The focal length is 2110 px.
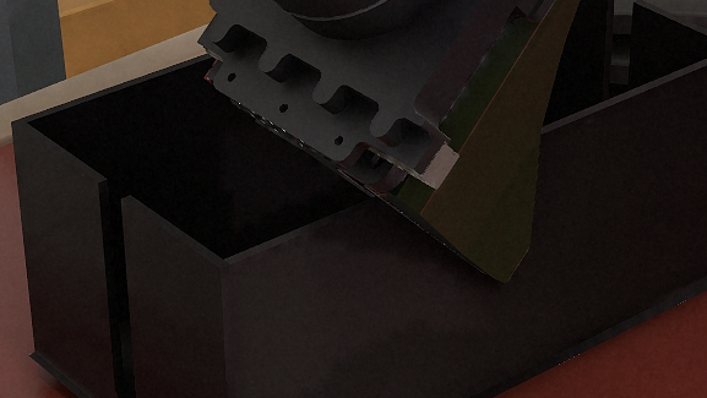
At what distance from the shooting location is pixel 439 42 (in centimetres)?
45.1

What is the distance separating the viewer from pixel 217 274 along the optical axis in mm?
483

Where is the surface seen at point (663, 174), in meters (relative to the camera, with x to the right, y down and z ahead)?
(0.084, -0.007, 0.574)

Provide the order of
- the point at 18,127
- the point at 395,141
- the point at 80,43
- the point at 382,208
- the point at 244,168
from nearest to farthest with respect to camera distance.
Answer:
1. the point at 395,141
2. the point at 382,208
3. the point at 18,127
4. the point at 244,168
5. the point at 80,43

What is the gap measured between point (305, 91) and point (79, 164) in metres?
0.08

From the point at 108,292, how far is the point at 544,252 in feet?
0.38

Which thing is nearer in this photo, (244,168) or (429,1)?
(429,1)

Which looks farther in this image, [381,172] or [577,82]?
[577,82]

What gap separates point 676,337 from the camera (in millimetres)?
585

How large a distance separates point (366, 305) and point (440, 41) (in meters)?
0.09

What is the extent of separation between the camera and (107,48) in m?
1.71

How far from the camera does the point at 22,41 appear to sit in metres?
1.06

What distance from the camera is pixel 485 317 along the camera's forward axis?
54.9cm

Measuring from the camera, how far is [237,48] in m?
0.49

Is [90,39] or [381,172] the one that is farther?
[90,39]

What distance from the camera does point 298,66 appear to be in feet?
1.57

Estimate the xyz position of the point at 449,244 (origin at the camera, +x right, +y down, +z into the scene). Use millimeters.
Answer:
(23, 11, 516)

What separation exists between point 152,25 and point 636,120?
120.5cm

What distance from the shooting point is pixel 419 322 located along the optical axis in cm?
53.3

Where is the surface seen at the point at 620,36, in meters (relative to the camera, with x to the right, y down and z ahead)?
(0.088, -0.054, 0.699)

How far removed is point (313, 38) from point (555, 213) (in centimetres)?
10.7

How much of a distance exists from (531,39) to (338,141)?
0.05 metres

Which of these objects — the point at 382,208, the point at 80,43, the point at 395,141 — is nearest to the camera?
the point at 395,141
